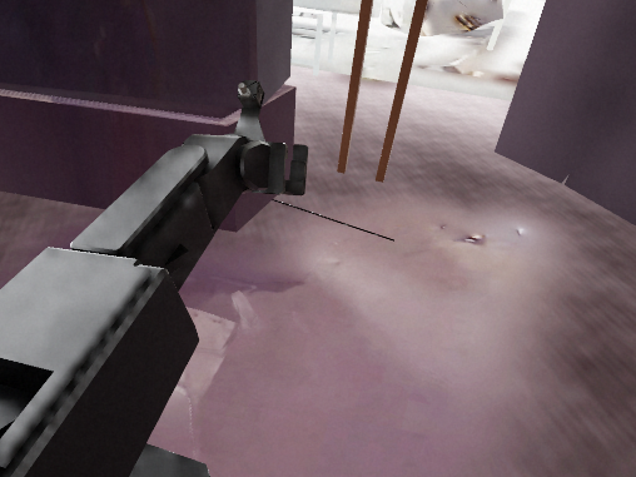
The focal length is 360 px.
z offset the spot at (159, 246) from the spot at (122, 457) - 6.7 cm
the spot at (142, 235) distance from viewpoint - 24.7 cm
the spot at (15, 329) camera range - 17.8 cm
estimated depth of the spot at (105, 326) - 17.9 cm
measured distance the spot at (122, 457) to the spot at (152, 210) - 15.7 cm
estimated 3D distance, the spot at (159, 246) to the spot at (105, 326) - 8.8 cm
